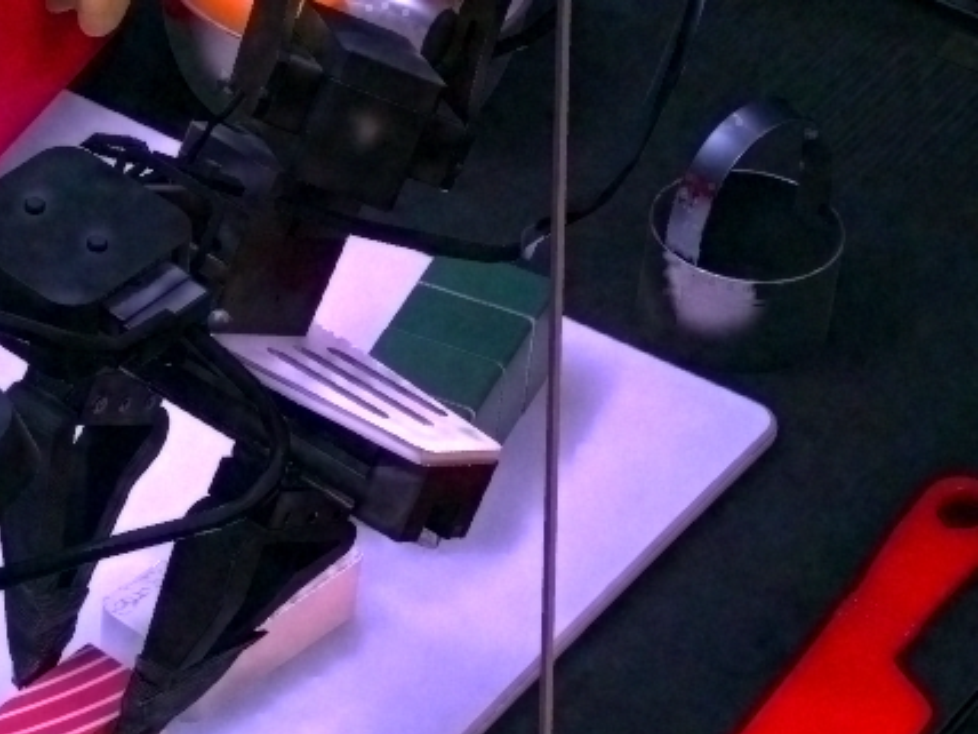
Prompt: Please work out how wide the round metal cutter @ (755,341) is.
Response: 0.06 m

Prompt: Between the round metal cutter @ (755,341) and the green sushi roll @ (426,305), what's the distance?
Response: 0.11 m

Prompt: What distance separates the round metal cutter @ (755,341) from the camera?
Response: 1.60 m

